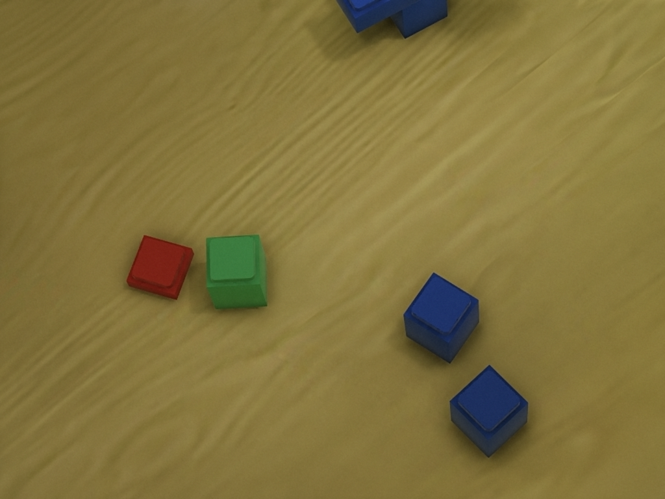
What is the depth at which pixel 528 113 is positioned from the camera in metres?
1.178

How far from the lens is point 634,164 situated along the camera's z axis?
115.9 centimetres

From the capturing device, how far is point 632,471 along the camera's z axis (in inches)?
42.82

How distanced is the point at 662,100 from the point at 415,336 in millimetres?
222

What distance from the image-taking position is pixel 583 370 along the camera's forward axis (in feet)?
3.651

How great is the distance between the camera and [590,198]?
1.153 m

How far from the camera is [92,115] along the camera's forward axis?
1203 millimetres

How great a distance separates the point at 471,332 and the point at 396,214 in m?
0.091

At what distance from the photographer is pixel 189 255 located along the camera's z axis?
1151mm

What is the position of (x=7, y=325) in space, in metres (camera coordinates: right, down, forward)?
(-0.201, 0.047, 1.153)

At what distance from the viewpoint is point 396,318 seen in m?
1.134

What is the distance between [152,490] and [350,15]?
314mm

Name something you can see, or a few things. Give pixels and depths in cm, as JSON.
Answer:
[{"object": "red brick", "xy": [165, 258], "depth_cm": 114.6}, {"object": "green brick", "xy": [245, 269], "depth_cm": 110.8}, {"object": "dark blue brick", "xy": [494, 410], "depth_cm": 106.3}]

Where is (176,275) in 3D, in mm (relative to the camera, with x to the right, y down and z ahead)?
(-96, 16, 1144)

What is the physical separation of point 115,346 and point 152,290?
4.1 centimetres

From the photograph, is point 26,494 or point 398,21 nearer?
point 26,494

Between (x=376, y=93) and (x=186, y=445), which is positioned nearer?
(x=186, y=445)
